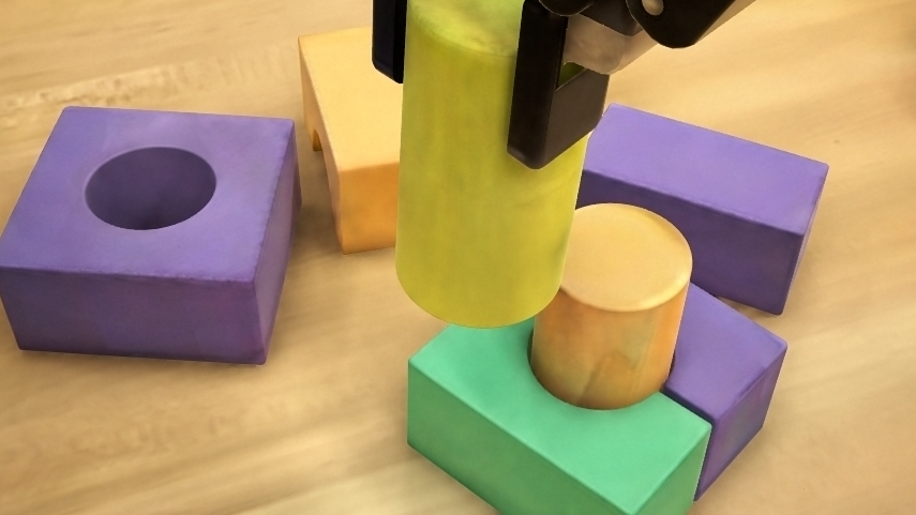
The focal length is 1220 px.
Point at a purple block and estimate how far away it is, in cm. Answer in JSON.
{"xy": [133, 254], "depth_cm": 35.3}
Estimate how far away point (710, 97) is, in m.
0.485
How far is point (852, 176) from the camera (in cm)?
45.4
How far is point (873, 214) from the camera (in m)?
0.439
